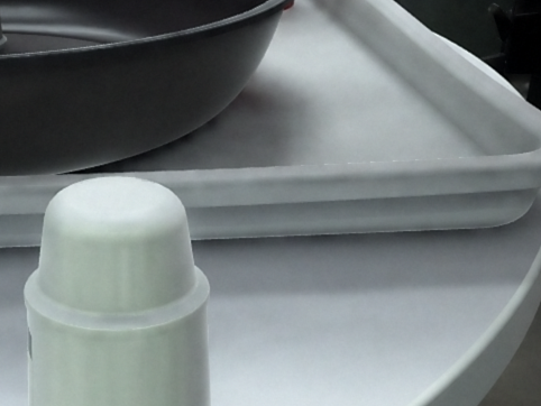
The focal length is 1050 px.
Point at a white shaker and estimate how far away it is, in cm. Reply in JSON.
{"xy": [111, 279], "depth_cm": 20.2}
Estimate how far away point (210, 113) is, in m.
0.424
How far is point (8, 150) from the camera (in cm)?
36.5
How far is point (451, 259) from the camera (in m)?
0.356
